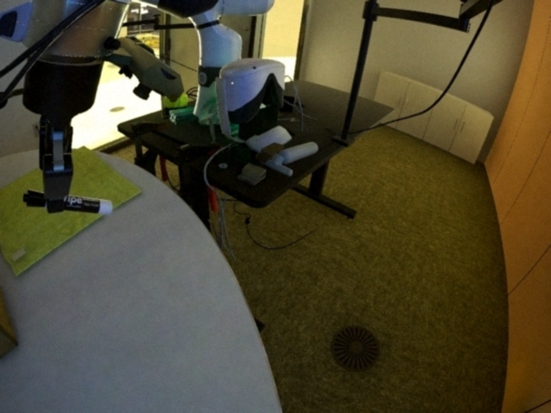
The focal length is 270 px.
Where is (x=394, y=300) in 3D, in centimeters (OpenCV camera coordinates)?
(59.6, 47.0, 119.5)

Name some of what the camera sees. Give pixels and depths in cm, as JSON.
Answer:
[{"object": "dry-erase marker", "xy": [74, 206], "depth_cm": 25.4}, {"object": "small stepped block", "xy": [251, 174], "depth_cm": 53.2}]

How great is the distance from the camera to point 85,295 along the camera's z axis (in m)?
0.298

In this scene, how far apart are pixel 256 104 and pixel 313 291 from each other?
0.955m

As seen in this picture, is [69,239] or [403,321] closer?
[69,239]

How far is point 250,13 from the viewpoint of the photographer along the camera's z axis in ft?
1.781

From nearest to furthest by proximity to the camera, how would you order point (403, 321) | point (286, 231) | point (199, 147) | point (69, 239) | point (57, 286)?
point (57, 286) < point (69, 239) < point (199, 147) < point (403, 321) < point (286, 231)

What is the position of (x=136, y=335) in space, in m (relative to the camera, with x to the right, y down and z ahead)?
(-0.171, 0.159, 0.273)

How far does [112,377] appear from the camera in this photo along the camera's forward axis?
222mm

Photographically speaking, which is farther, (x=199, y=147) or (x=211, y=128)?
(x=211, y=128)

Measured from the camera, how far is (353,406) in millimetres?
778

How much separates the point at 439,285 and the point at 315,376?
907 millimetres

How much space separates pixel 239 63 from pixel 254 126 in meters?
0.146

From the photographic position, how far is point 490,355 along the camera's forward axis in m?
0.901

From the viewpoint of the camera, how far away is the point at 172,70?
0.641 ft

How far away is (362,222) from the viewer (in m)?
1.661

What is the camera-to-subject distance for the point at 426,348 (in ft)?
3.201

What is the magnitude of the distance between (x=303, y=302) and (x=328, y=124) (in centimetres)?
77.2
